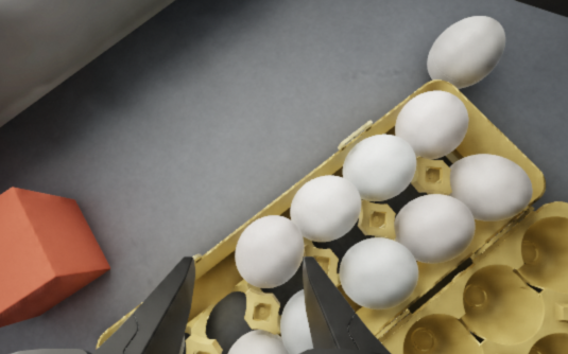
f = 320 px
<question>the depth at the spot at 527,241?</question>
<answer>8.5 in.</answer>
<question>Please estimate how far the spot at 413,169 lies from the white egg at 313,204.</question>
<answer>2.3 in.</answer>
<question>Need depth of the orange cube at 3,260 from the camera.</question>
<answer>6.6 in.</answer>
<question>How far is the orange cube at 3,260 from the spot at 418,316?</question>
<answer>9.1 in.</answer>
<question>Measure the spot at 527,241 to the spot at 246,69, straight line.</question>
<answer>8.9 in.</answer>
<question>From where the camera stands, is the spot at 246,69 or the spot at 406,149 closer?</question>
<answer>The spot at 406,149.</answer>
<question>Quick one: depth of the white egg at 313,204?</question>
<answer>7.0 in.</answer>
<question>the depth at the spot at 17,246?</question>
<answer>6.7 in.</answer>
